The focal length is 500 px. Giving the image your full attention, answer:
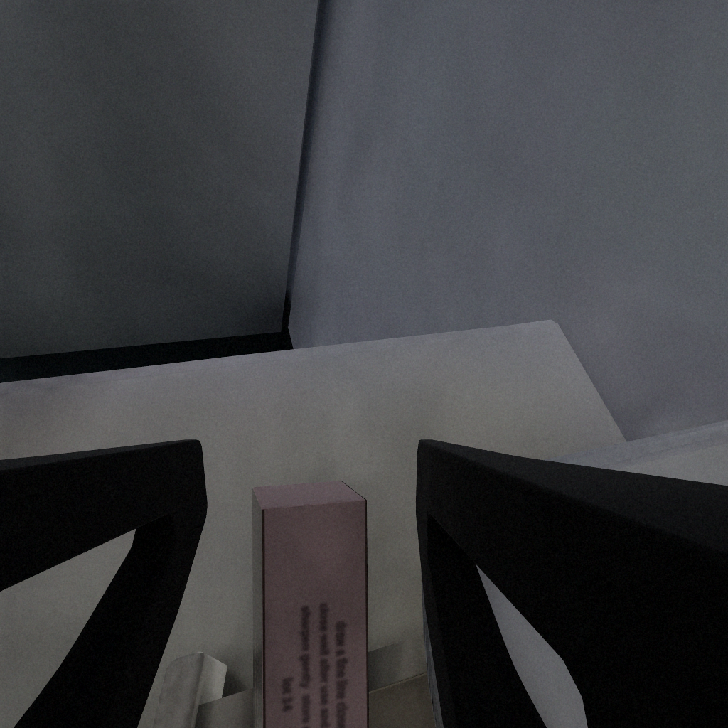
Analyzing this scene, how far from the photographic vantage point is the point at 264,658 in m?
0.093

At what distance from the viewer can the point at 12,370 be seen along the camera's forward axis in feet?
3.316

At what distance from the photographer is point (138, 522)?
2.46 inches

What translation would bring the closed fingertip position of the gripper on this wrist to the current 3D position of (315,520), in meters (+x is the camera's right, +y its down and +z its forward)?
(0.000, 0.011, 0.008)

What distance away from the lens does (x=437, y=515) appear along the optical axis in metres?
0.065

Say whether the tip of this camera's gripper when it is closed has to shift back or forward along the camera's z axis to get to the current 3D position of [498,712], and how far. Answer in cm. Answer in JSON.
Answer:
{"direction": "back", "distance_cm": 3.2}

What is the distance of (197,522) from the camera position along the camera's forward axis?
83mm

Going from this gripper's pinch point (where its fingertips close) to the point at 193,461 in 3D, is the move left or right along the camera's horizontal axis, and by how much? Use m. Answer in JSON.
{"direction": "left", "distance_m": 0.018}

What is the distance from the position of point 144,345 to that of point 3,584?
3.789 ft

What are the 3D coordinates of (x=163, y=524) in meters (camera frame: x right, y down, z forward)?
(-0.029, 0.023, 0.073)

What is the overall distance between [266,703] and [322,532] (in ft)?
0.105

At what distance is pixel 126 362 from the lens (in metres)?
1.071

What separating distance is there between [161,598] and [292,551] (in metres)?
0.029

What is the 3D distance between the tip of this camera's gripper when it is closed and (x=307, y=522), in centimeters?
1.4

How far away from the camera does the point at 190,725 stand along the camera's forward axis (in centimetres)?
10.4

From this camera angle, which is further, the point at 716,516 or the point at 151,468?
the point at 151,468

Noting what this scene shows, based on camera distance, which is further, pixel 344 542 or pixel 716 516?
pixel 344 542

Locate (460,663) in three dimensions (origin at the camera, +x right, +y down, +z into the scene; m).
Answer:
(0.012, 0.036, 0.060)

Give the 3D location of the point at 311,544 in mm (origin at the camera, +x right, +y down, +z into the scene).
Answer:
(-10, 35, 96)

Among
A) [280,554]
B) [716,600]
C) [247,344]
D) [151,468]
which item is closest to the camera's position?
[716,600]

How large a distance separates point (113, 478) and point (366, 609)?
2.45 inches

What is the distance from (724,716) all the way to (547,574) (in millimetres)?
14

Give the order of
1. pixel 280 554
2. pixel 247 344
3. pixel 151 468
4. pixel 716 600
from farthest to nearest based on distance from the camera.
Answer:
pixel 247 344 → pixel 280 554 → pixel 151 468 → pixel 716 600

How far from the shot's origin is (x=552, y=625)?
30 mm

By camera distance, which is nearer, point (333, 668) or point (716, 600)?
point (716, 600)

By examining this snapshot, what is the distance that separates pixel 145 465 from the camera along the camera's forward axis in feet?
0.210
